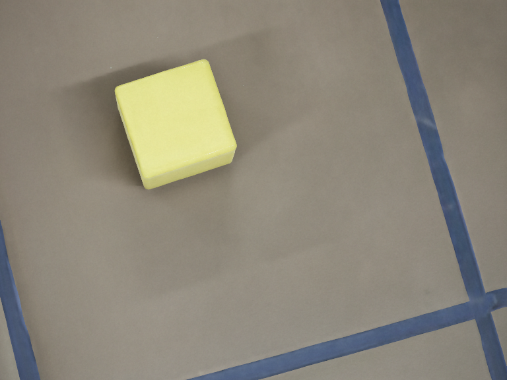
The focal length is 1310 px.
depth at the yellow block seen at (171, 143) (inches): 25.7
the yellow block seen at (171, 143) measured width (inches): 2.0
